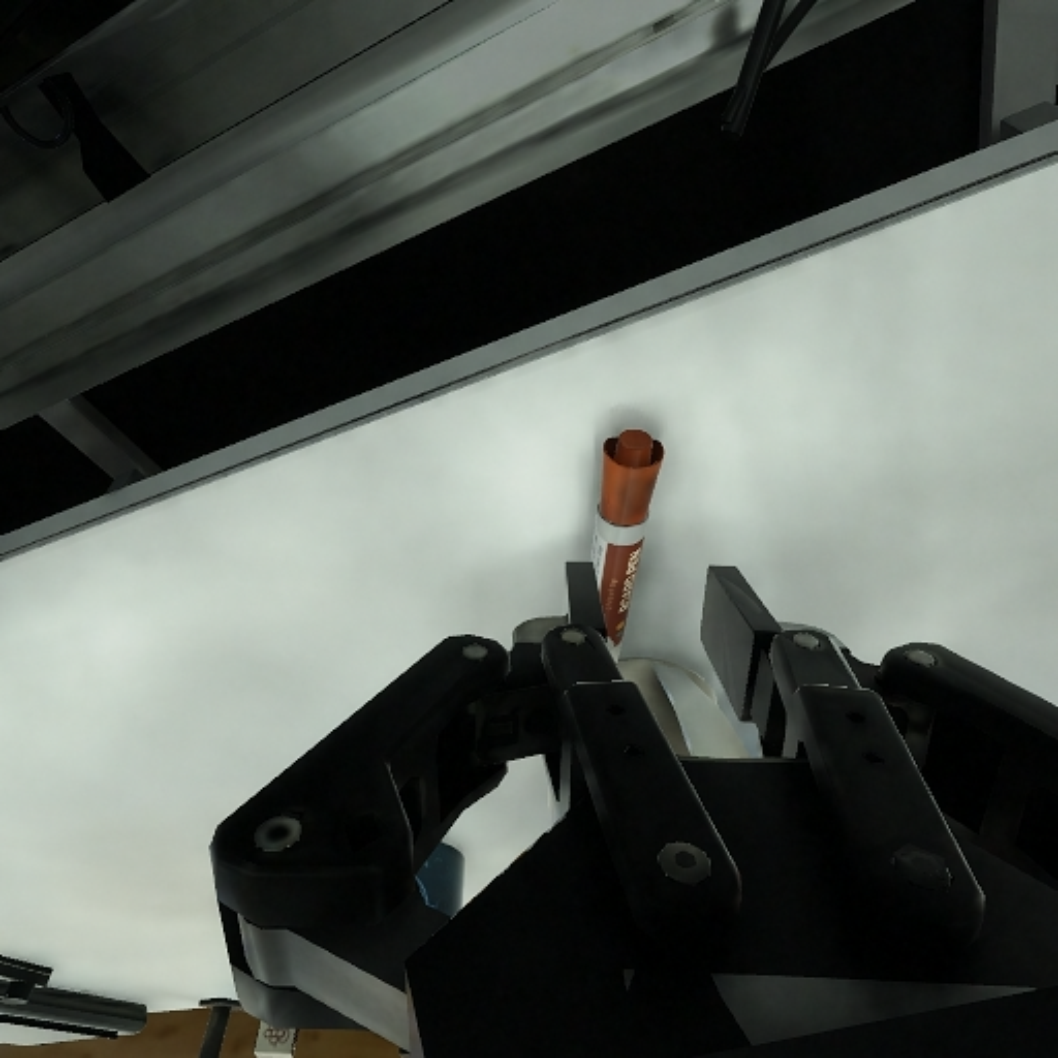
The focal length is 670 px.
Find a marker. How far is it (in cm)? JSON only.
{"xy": [637, 449], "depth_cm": 20.1}
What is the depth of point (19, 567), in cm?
25.9
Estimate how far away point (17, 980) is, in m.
0.721
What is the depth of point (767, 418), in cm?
20.7
